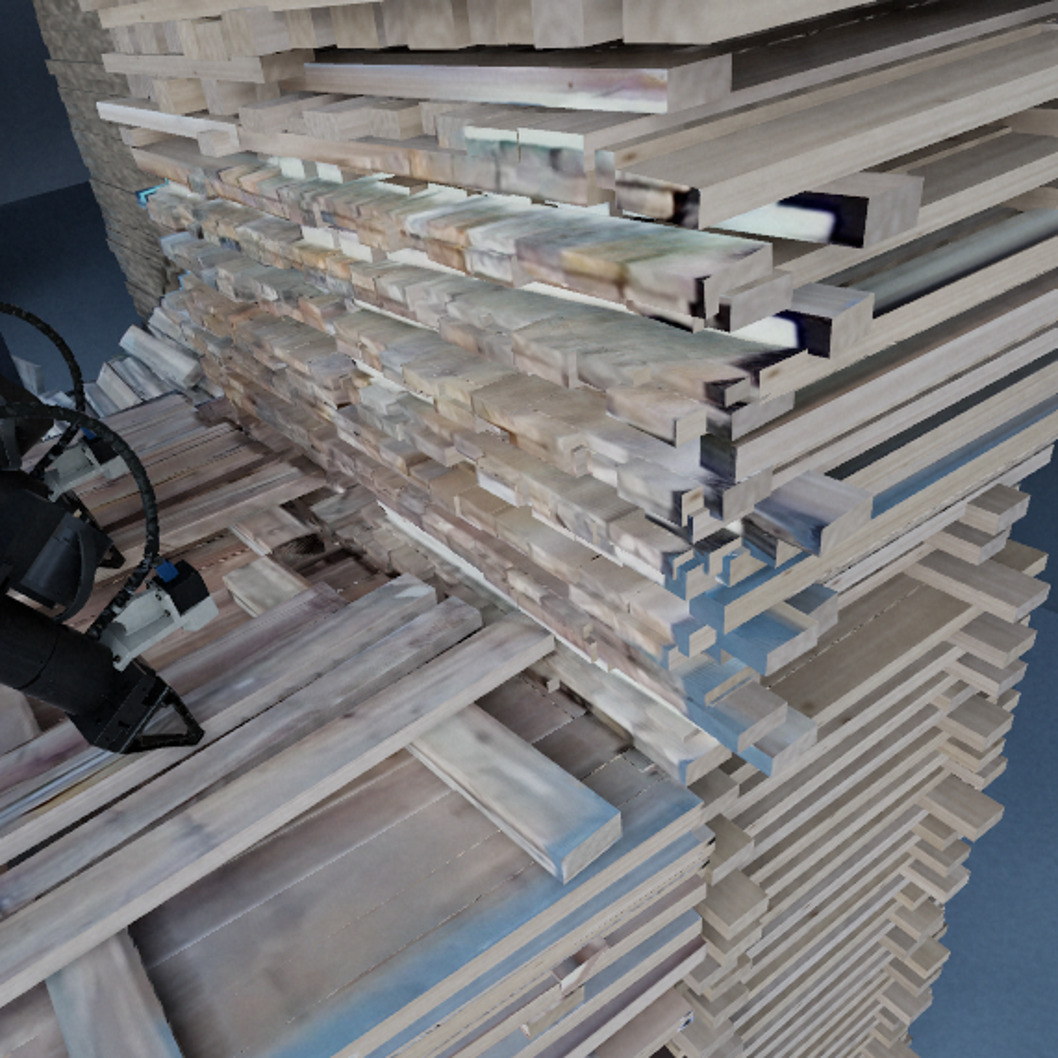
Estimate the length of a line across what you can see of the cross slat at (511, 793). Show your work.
Actual size ≈ 6.4 cm
Edge pixels: (490, 818), (544, 755)
Apparent size = sqrt((544 - 490)^2 + (818 - 755)^2) = 83 px
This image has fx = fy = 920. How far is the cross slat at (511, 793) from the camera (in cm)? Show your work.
Depth = focal length * actual size / apparent size = 920 * 6.4 / 83 = 70.9 cm
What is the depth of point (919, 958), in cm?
121.7
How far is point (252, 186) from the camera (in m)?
0.918
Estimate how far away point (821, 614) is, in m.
0.696
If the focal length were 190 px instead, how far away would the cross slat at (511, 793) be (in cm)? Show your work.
Depth = focal length * actual size / apparent size = 190 * 6.4 / 83 = 14.7 cm
